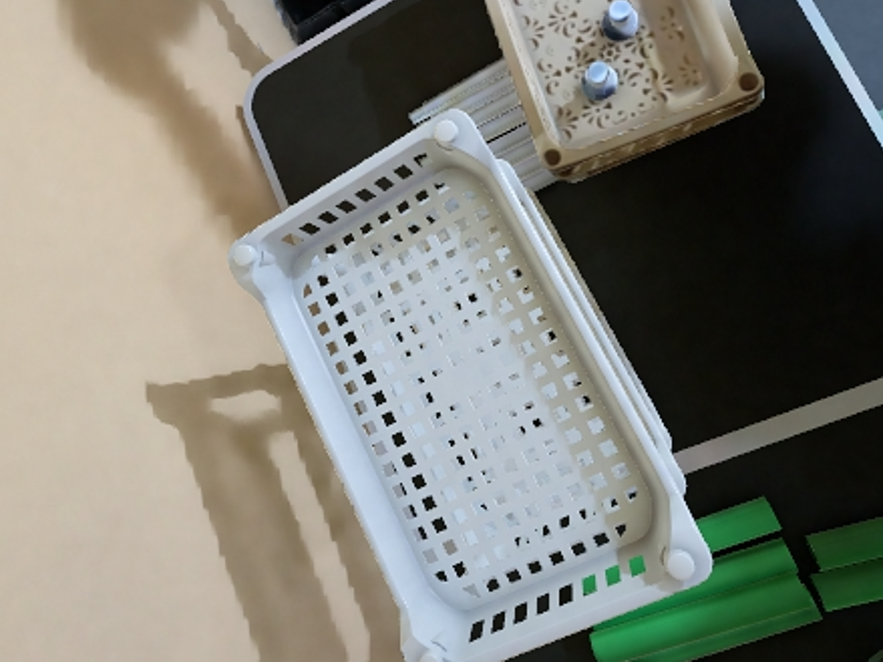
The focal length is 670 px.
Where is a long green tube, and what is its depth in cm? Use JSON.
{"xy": [871, 588], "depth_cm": 58.6}
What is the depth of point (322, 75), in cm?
80.5
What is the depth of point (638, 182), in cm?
69.2
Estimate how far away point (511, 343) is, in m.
0.398
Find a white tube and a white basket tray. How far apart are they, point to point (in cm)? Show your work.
White tube: at (463, 89), depth ≈ 73.5 cm
White basket tray: at (318, 391), depth ≈ 42.0 cm
Offset across the image ≈ 29.2 cm
Depth offset = 73.5 - 42.0 = 31.5 cm
Total distance = √(offset across the image² + depth offset²) = √(29.2² + 31.5²) = 43.0 cm
